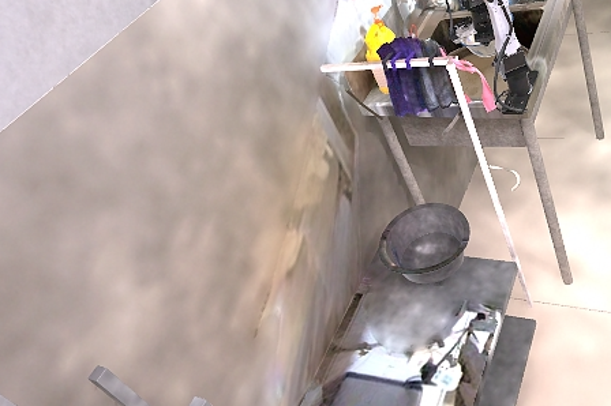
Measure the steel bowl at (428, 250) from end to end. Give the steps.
Real size ≈ 27.6 cm
Endpoints: (413, 281), (434, 203)
Size in pixels = √((434 - 413)² + (281 - 203)²) = 81 px
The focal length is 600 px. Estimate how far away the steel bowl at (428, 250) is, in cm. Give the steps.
Depth = focal length · real size / size in pixels = 600 · 27.6 / 81 = 204.4 cm
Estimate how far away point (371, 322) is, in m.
1.91
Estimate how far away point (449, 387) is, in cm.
165.0
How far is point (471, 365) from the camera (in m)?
1.68
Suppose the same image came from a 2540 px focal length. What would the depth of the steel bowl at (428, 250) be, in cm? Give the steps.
Depth = focal length · real size / size in pixels = 2540 · 27.6 / 81 = 865.5 cm
